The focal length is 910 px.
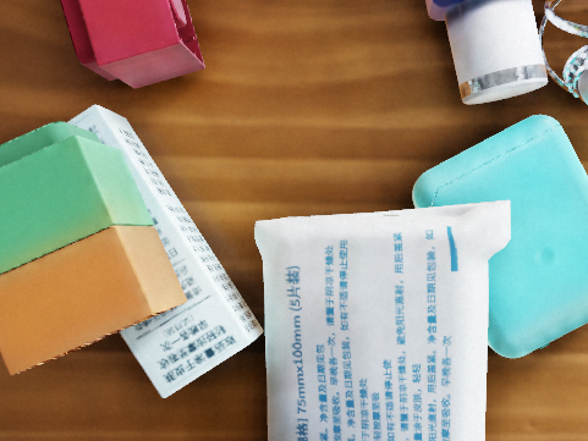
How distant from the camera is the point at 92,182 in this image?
0.182 metres

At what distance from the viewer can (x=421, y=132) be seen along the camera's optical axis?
0.233 meters

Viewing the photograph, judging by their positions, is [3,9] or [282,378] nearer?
[282,378]

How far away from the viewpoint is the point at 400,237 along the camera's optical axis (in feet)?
0.664

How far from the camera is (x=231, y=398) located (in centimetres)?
23.6

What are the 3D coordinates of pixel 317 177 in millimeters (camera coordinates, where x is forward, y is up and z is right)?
(235, 11, 6)

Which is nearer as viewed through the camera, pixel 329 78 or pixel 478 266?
pixel 478 266

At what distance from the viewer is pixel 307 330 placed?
21.0 cm

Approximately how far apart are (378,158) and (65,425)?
0.107 meters

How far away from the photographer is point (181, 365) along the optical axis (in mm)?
212

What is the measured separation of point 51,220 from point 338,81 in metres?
0.086

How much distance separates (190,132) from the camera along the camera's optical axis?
0.238 metres

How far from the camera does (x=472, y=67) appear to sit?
214mm

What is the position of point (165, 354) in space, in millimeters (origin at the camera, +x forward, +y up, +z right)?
(212, -31, -30)

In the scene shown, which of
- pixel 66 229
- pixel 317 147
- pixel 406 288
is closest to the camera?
pixel 66 229

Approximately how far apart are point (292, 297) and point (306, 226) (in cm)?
1.7

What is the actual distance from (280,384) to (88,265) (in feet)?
0.189
